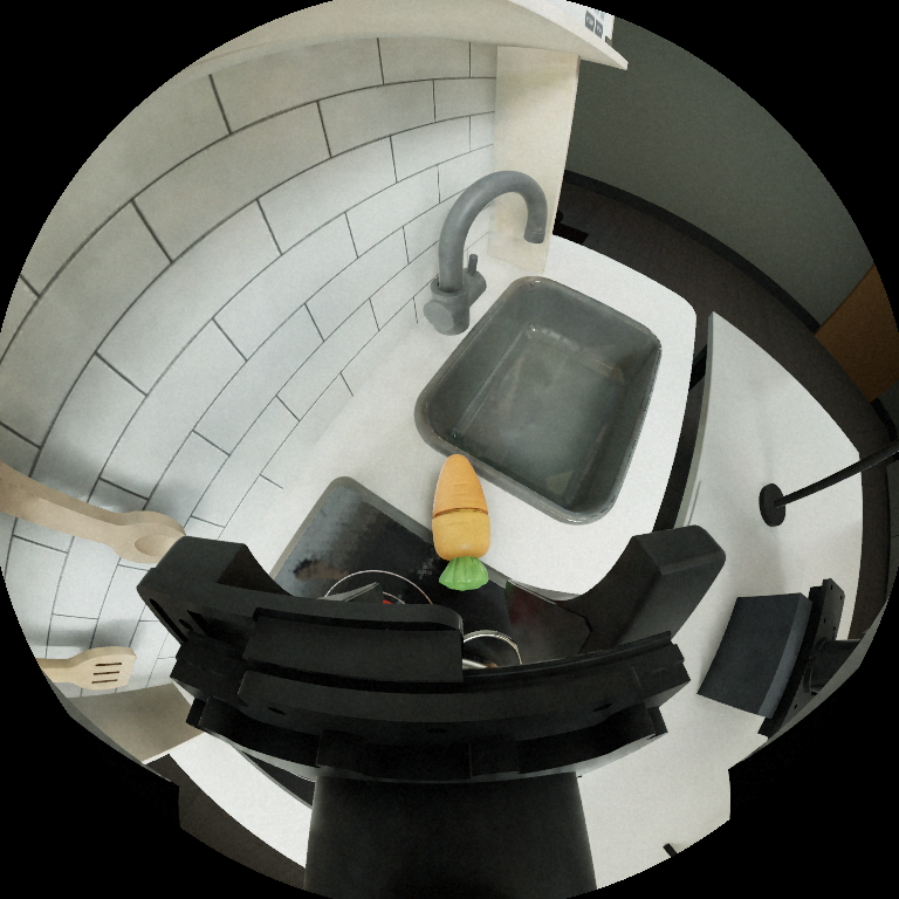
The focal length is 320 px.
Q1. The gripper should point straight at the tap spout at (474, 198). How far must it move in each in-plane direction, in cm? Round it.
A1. The gripper is lined up with the tap spout at (474, 198) once it moves 2 cm to the right and 21 cm up.

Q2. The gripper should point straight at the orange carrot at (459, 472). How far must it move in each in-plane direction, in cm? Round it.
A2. The gripper is lined up with the orange carrot at (459, 472) once it moves 1 cm to the right and 3 cm up.

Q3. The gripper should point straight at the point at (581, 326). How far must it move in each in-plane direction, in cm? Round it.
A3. The gripper is lined up with the point at (581, 326) once it moves 16 cm to the right and 12 cm up.

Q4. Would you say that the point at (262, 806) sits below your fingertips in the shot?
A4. Yes.

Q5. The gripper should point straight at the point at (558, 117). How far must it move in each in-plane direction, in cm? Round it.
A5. The gripper is lined up with the point at (558, 117) once it moves 10 cm to the right and 32 cm up.

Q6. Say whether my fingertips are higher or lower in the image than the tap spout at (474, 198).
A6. In the image, the fingertips appear lower than the tap spout at (474, 198).

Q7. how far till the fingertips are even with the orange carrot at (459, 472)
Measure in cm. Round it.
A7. In the gripper's forward direction, the gap from the tips to the orange carrot at (459, 472) measures 7 cm.

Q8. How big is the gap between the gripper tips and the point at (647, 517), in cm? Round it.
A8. The point at (647, 517) is located 17 cm from the end effector's fingertips.

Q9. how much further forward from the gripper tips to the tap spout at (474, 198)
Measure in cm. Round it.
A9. Measured along the approach axis, the fingertips are short of the tap spout at (474, 198) by 13 cm.

